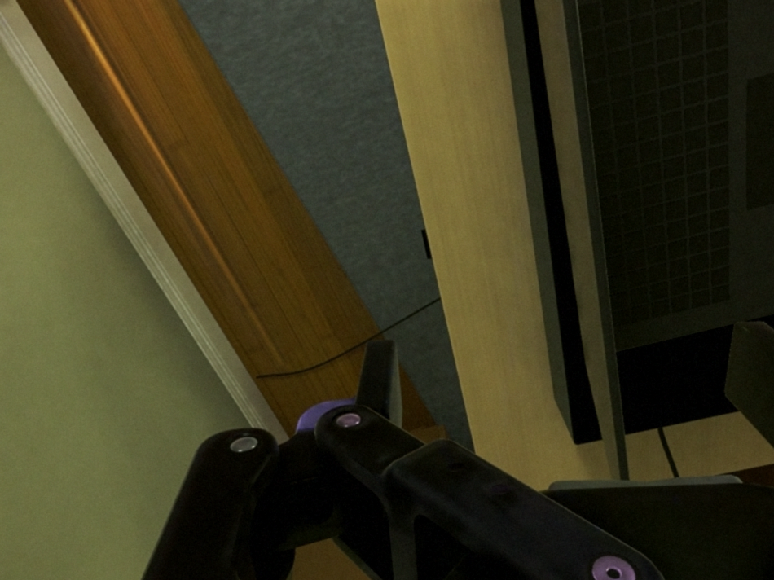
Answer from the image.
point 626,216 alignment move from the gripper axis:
5.5 in right, 1.7 in down.
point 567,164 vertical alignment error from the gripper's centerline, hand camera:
0.8 in up.
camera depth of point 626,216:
20.6 in.
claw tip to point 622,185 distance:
15.1 in.
